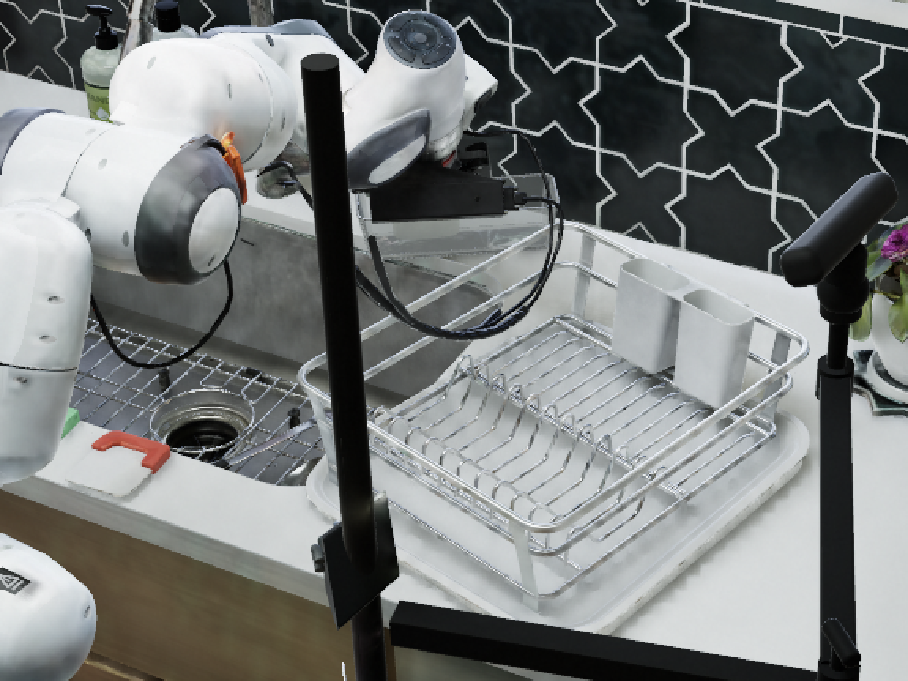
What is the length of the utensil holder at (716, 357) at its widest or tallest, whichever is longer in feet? Approx. 0.5 ft.
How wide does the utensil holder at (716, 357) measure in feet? Approx. 0.3 ft.
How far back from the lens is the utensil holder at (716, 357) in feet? Approx. 6.3 ft.
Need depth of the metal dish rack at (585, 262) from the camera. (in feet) Approx. 6.8 ft.
